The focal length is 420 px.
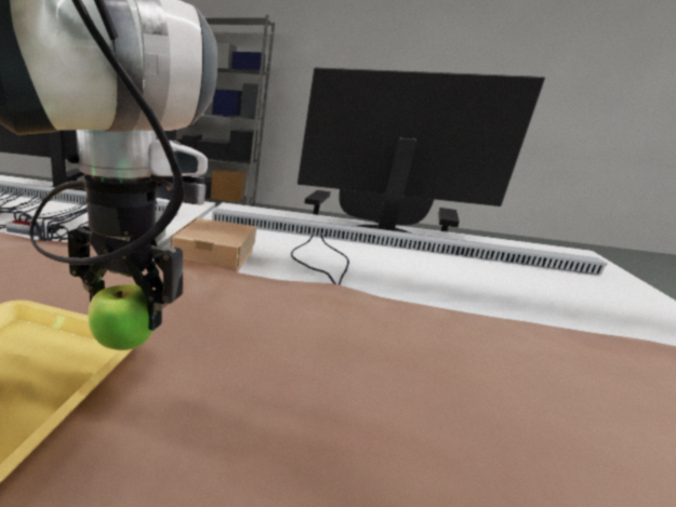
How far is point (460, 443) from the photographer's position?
57.8 centimetres

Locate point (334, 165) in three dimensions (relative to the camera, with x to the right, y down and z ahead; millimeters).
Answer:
(-51, -278, 1428)

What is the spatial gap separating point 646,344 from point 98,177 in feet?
3.24

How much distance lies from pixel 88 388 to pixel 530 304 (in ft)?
3.17

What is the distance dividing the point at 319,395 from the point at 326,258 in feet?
2.02

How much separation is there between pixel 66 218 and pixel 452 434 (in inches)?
45.39

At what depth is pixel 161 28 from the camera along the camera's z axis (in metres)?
0.27

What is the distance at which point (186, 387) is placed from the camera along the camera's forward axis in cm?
53.4

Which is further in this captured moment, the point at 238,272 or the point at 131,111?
the point at 238,272

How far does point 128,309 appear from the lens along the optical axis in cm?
41.7

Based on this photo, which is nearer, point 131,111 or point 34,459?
point 131,111

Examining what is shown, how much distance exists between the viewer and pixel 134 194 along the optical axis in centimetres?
38.3

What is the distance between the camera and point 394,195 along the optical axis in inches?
56.85

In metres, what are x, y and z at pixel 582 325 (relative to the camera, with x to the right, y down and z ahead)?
(0.441, 0.151, 1.055)

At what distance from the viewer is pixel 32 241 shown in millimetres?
359

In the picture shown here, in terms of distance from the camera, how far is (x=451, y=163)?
1442 millimetres

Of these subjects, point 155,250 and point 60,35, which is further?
point 155,250

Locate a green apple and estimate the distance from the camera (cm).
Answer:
[124,309], 41.5 cm
